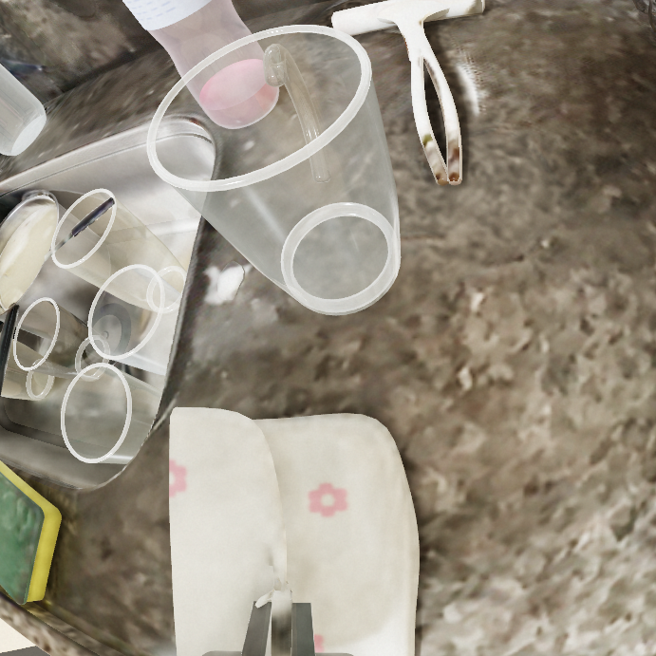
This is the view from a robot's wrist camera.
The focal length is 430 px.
Starting from the current fingertip position, how should the arm move in the gripper frame to reach the clear glass mug seen at (x=290, y=142)?
Relative to the jaws and in their own frame, the clear glass mug seen at (x=290, y=142) is 0.2 cm to the right, 20.3 cm up and 5.1 cm forward.

How far left or right should I steer the arm to line up with the green sponge seen at (x=26, y=523)?
The left-right offset of the green sponge seen at (x=26, y=523) with respect to the end effector is 17.2 cm to the left.

How far in front of the tool tip does the green sponge seen at (x=26, y=523) sit along the gripper's pointing direction, ignoring sideways offset?
Measured along the approach axis, the fingertips are short of the green sponge seen at (x=26, y=523) by 9.9 cm.

